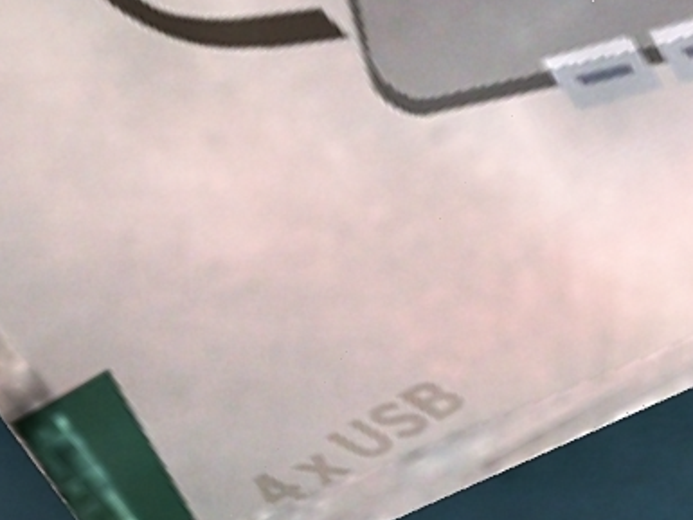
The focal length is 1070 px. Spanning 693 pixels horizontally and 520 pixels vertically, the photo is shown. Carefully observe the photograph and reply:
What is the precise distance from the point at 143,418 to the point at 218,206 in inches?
1.19

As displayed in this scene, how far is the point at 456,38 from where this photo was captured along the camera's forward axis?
0.118 meters

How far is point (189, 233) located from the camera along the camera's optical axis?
0.125 m

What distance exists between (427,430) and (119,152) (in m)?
0.053

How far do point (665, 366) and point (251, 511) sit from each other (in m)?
0.057

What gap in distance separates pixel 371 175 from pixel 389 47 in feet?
0.049

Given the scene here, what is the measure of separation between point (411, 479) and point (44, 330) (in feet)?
0.167

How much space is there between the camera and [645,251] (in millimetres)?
131

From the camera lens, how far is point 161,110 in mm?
119

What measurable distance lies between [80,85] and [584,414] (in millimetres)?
75

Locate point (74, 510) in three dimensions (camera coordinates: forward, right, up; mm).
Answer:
(139, -35, -33)

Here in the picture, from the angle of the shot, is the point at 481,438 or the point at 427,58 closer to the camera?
the point at 427,58

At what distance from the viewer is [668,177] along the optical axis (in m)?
0.127

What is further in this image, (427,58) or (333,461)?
(333,461)

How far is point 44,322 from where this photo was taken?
0.128 m

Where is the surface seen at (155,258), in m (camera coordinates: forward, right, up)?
(0.126, -0.023, 0.000)

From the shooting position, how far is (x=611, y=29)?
119 millimetres

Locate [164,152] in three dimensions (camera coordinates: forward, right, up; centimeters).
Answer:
(12.1, -2.1, 1.2)

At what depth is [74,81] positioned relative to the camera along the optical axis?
0.117 meters

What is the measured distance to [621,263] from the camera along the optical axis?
0.430ft
